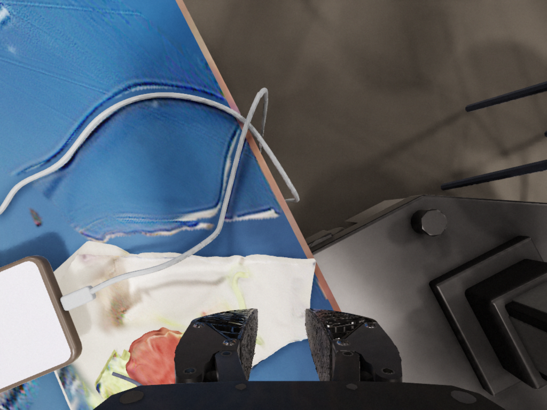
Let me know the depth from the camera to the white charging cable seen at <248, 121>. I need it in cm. 23.5 cm
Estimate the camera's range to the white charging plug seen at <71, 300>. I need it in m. 0.210 m
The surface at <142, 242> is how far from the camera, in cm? 24.4 cm
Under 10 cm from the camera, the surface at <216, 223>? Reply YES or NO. NO
